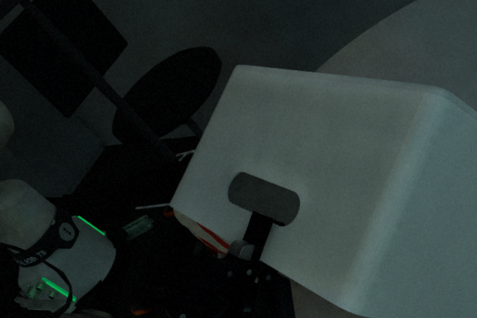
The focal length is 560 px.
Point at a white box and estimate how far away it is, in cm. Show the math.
Location: (416, 174)
Edge pixels: (349, 311), (400, 82)
Apparent size = √((400 − 349)² + (311 − 82)²) = 235 px
Actual size ≈ 16.4 cm
Depth = focal length × actual size ÷ apparent size = 560 × 16.4 ÷ 235 = 39.1 cm
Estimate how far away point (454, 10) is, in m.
1.138
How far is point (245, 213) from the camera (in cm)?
47.5
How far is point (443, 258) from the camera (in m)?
0.413
